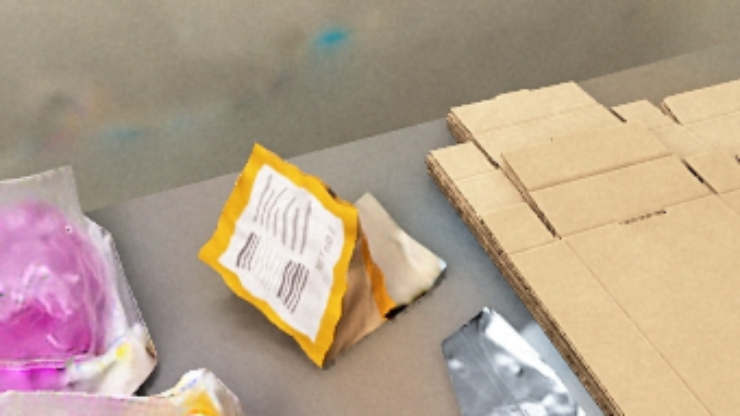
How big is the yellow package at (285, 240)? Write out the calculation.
True span ≈ 12.1 cm
Endpoints: (231, 194), (380, 323)
Span in the image = √((380 − 231)² + (323 − 194)²) = 197 px
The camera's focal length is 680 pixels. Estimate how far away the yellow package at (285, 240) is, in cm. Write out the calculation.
Depth = focal length × true span / span in the image = 680 × 12.1 / 197 = 41.8 cm
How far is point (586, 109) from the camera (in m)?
0.56
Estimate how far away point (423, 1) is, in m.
0.91
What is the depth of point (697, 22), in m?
1.17
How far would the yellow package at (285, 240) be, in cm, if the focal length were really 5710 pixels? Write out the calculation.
Depth = focal length × true span / span in the image = 5710 × 12.1 / 197 = 350.7 cm
